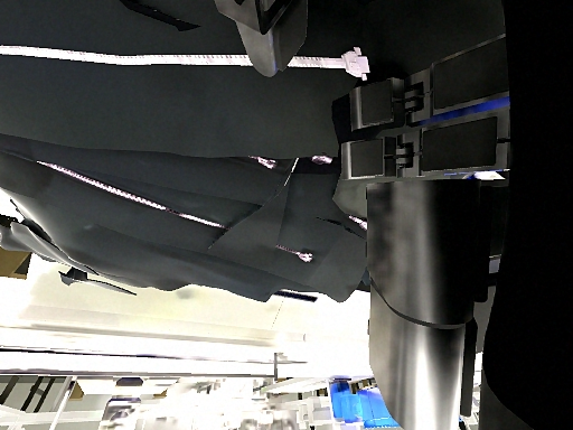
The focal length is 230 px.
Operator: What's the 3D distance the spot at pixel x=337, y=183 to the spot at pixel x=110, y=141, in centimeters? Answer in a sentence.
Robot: It comes to 17.9cm.
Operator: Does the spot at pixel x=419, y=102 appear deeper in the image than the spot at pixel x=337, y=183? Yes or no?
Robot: no
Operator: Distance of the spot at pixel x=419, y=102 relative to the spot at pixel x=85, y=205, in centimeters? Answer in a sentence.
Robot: It's about 28.5cm.
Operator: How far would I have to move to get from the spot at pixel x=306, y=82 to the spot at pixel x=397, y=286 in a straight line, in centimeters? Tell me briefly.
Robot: Looks like 14.7cm.
